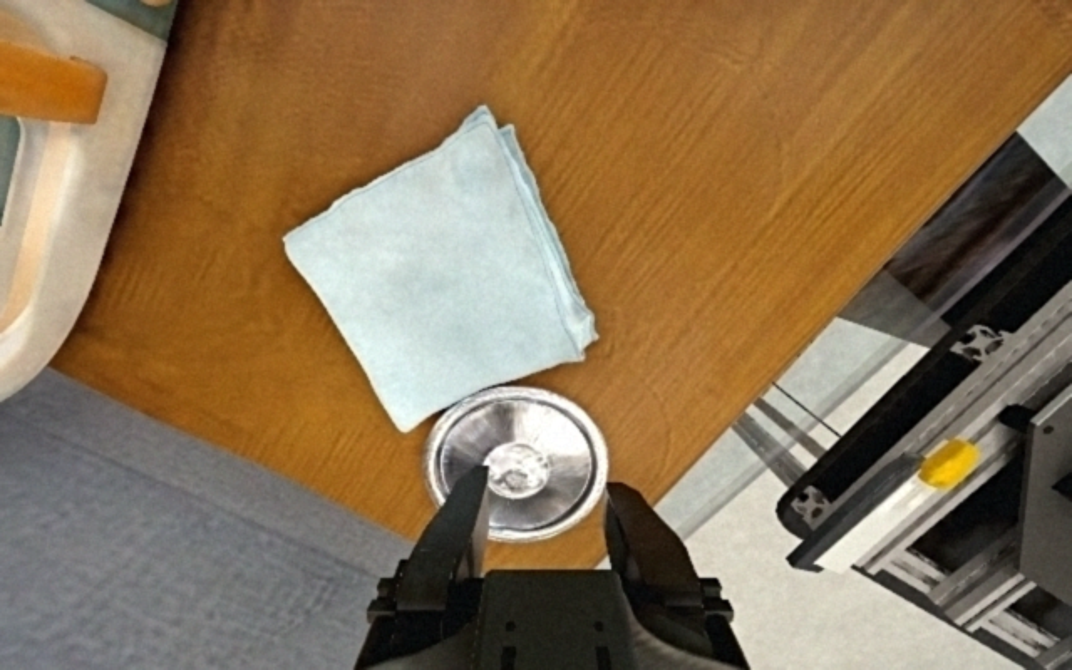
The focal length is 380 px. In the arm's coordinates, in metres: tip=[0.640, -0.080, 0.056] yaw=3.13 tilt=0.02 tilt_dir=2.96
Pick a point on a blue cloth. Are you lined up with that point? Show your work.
Blue cloth: pixel (508, 305)
Going straight down, the gripper lands at: (542, 430)
Offset right in the picture ≈ -0.015 m
Offset up in the picture ≈ 0.069 m
Picture right, in the arm's axes = (cos(yaw), sin(yaw)) = (cos(3.13), sin(3.13)) = (-1.000, 0.012)
Picture up, in the arm's axes = (-sin(yaw), cos(yaw)) = (-0.012, -1.000)
Move = offset right × picture right + offset up × picture up = -0.015 × (-1.000, 0.012) + 0.069 × (-0.012, -1.000) = (0.014, -0.069) m
New position = tip + move = (0.640, -0.080) + (0.014, -0.069) = (0.654, -0.149) m
Length of the move = √(0.014² + (-0.069)²) = 0.070 m
Lined up (within 0.02 m)? 0.070 ≥ 0.02, so no
